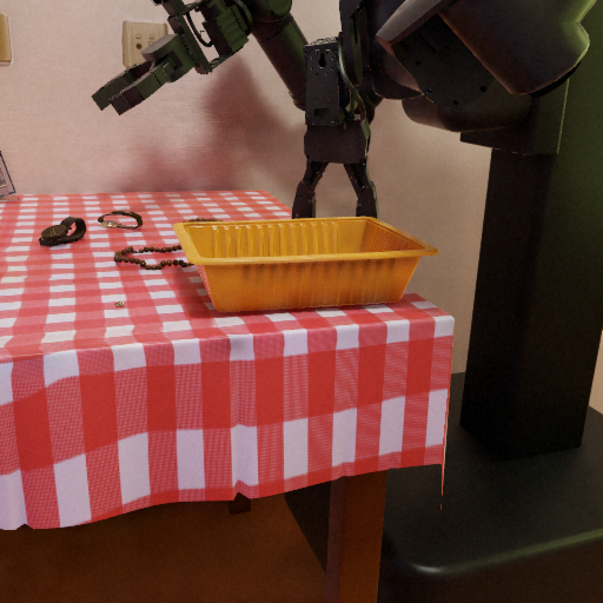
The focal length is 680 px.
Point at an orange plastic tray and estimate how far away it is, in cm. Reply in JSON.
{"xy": [307, 271], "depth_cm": 68.6}
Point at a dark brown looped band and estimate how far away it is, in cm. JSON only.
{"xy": [111, 224], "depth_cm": 106.3}
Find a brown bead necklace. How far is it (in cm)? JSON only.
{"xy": [164, 264], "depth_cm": 85.4}
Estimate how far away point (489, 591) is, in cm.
98.0
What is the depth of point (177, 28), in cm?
109.1
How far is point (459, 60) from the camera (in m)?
0.64
